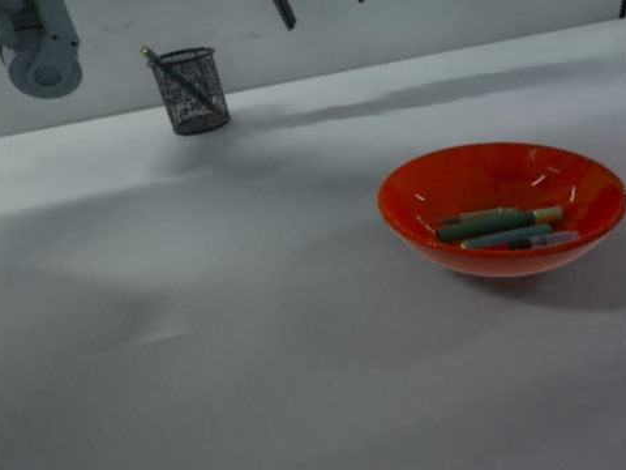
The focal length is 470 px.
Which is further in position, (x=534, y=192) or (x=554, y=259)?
(x=534, y=192)

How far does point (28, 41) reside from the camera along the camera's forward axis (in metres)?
0.48

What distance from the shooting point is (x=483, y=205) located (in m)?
0.35

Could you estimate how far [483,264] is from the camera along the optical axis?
0.25 metres

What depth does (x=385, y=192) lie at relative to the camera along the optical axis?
32.8cm

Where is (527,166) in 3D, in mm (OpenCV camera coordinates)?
(163, -52, 346)

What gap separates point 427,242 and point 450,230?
5.6cm

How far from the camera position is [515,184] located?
1.147 feet

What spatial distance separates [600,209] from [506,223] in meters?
0.06

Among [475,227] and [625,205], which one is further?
[475,227]

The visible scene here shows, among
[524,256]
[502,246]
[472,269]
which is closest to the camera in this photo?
[524,256]

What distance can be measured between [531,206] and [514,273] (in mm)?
99

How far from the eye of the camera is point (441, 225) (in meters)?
0.34

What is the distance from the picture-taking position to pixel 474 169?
1.194 ft

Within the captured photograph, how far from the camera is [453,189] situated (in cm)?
36.2

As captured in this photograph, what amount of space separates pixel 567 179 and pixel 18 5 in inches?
21.01

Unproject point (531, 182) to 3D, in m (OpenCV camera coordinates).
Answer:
(0.164, -0.040, 0.343)
